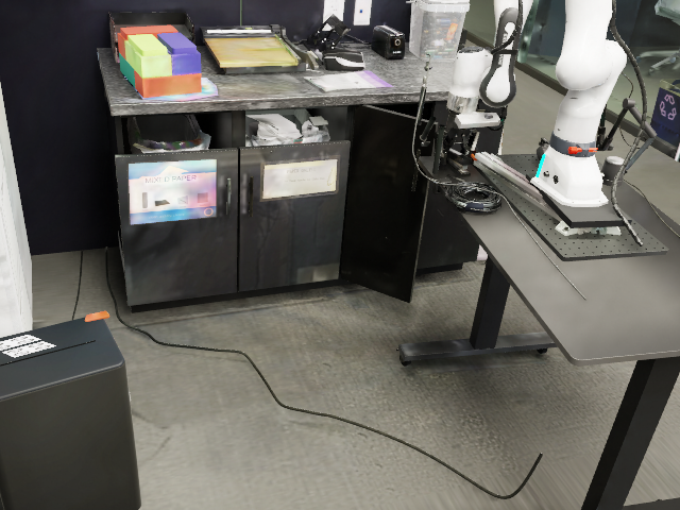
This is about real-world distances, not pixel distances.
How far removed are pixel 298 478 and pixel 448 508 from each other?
0.445m

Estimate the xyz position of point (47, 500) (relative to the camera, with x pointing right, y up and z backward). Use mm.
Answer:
(-719, -604, -1800)

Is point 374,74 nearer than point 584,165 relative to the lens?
No

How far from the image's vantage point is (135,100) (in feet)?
7.530

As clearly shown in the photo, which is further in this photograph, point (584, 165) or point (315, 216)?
point (315, 216)

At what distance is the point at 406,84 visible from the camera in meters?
2.638

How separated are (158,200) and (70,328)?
29.53 inches

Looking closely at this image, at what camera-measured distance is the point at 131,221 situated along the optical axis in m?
2.479

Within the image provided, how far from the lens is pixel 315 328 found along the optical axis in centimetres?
278.0

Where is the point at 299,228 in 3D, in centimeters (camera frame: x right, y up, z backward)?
(-15.2, 9.7, -272.1)

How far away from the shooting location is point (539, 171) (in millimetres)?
2025

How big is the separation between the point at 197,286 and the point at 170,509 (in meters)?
0.898

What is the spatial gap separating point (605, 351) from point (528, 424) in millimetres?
1001

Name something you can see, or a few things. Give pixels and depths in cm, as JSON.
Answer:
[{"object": "colorful building blocks", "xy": [152, 89], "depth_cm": 231.0}, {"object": "cabinet door", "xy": [175, 187], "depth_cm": 246.9}, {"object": "clear plastic bucket", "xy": [424, 13], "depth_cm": 282.3}, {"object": "black tray", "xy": [158, 18], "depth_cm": 274.6}, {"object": "blue big brick", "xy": [181, 47], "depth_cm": 230.3}, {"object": "paper cutter", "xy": [244, 48], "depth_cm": 269.6}]

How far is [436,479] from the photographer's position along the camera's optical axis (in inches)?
86.06

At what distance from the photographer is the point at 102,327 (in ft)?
6.015

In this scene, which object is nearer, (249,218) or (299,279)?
(249,218)

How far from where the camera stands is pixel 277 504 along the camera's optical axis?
206.7cm
